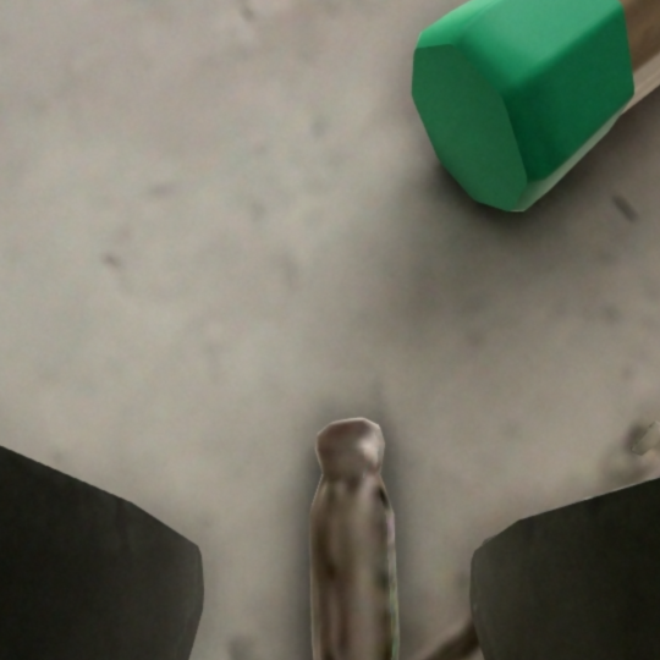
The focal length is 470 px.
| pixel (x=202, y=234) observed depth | 8.5 centimetres. |
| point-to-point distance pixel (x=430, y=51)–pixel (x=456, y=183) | 2.5 centimetres. |
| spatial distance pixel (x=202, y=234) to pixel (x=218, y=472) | 4.3 centimetres. |
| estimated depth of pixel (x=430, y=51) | 6.5 centimetres. |
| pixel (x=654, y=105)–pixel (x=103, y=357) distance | 11.0 centimetres. |
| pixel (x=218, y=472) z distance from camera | 8.3 centimetres. |
